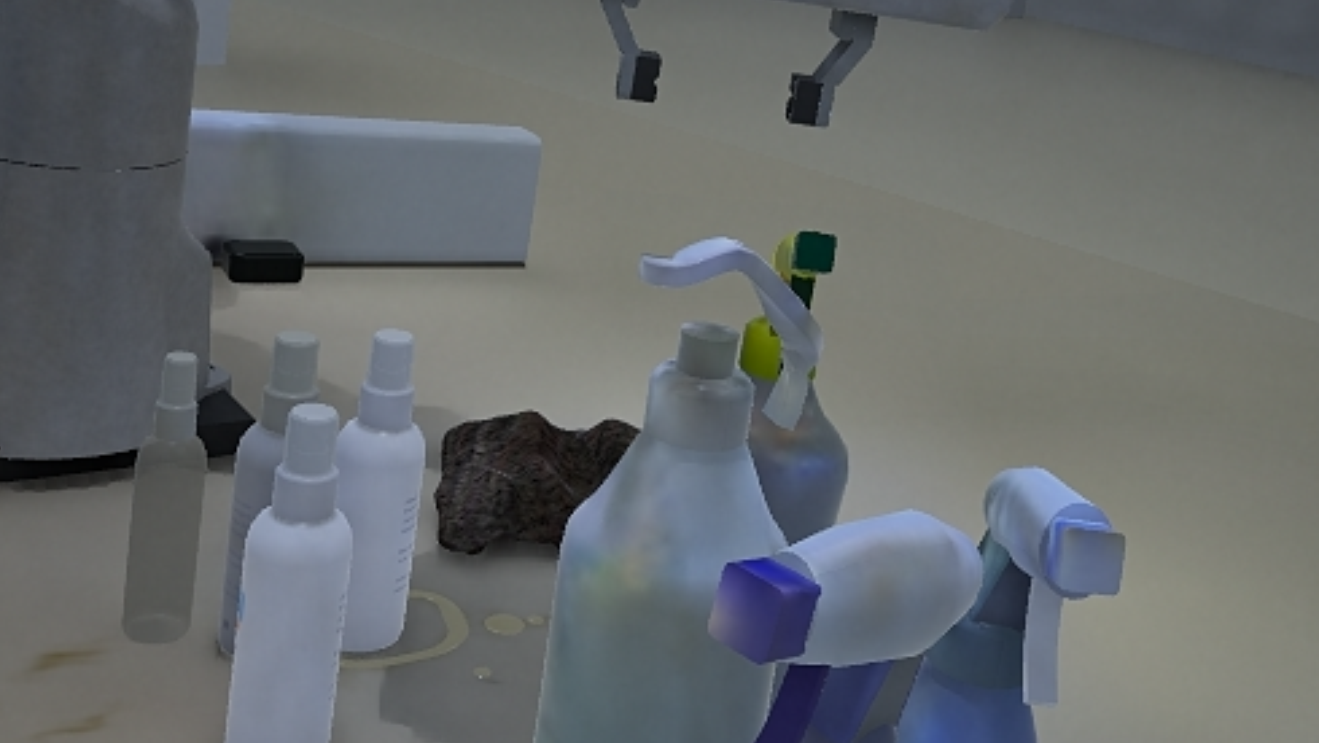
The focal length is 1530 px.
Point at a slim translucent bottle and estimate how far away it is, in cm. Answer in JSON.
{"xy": [149, 574], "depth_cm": 61.1}
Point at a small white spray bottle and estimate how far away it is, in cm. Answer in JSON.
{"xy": [305, 668], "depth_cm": 54.2}
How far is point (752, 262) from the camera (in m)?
0.450
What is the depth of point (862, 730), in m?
0.372
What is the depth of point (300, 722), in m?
0.546
